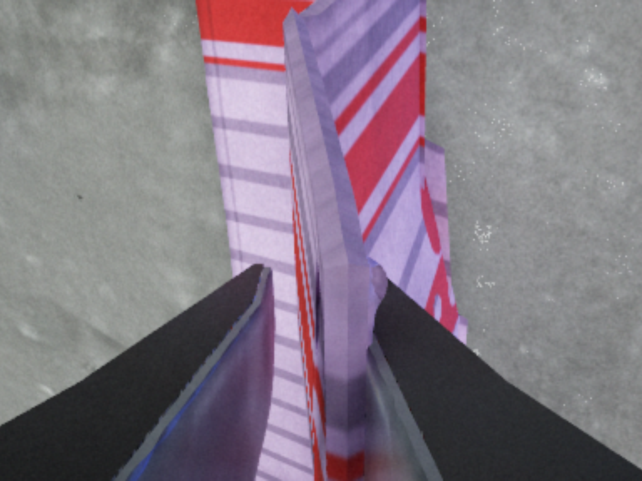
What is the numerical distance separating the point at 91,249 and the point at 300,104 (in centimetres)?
36.6

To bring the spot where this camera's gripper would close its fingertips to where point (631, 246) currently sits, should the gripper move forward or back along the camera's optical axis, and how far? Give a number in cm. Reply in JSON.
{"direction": "forward", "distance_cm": 16.4}

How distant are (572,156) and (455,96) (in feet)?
0.170

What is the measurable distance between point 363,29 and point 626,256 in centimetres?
17.1

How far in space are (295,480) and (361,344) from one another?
1.331ft

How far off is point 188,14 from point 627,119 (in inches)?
7.65

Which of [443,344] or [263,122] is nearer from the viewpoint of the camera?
[443,344]

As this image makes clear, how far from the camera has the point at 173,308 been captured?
1.351ft

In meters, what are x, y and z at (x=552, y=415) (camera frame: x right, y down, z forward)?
(0.018, 0.013, 0.049)

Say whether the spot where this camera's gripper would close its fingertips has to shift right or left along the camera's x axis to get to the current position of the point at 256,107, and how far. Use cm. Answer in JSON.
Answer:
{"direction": "left", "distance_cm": 2.9}

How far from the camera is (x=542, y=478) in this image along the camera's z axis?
0.041 m

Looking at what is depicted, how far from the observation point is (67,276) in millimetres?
447

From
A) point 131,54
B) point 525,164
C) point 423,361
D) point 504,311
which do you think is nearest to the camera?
point 423,361

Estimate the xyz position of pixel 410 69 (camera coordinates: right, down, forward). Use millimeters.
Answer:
(26, -50, 188)

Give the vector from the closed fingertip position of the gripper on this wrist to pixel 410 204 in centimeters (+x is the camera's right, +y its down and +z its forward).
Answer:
(3.0, -1.8, 11.5)

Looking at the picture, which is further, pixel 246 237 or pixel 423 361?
pixel 246 237

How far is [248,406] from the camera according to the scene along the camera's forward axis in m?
0.072

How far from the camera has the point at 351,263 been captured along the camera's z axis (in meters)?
0.055

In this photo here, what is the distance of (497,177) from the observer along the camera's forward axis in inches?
10.61

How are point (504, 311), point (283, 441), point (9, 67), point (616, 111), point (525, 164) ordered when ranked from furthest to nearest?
point (283, 441), point (9, 67), point (504, 311), point (525, 164), point (616, 111)

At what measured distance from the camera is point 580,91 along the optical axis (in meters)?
0.238

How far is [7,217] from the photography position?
0.444 m

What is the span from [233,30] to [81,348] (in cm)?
29.6

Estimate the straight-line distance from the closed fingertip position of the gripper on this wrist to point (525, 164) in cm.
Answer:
19.1

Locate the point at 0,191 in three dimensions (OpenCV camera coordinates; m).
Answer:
(-0.210, -0.032, 0.433)

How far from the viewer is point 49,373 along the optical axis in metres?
0.525

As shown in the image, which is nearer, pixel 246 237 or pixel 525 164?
pixel 525 164
